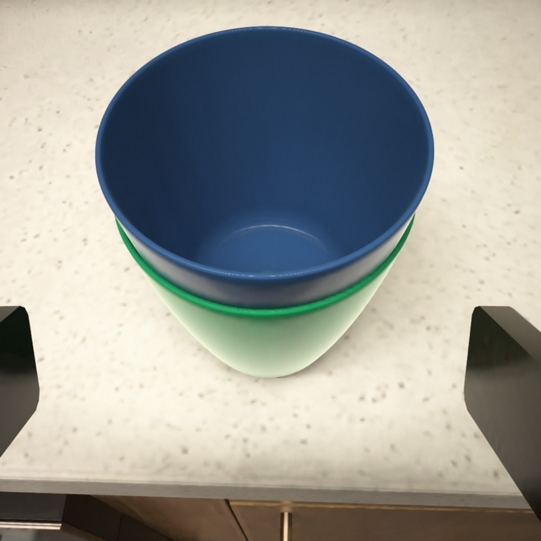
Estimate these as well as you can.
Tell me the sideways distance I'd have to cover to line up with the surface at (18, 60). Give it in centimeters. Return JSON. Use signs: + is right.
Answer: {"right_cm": -12.7}
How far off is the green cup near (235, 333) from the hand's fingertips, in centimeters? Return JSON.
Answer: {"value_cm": 1.7}
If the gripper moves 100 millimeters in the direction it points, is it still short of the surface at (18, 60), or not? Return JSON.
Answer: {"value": true}
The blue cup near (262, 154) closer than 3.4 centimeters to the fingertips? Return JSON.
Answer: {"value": false}
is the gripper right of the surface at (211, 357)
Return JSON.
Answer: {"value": true}
